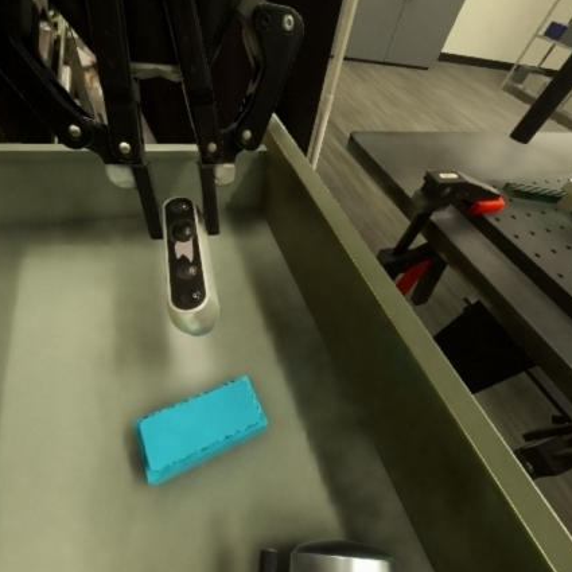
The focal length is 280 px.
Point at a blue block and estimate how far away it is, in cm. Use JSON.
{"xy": [232, 405], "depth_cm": 15.6}
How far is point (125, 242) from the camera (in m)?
0.24
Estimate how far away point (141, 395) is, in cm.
17.4
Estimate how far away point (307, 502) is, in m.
0.16
